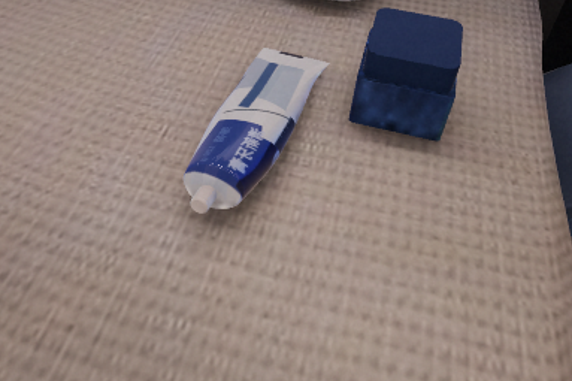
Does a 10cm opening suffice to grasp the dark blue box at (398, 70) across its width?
yes

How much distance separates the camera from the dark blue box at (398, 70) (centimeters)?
36

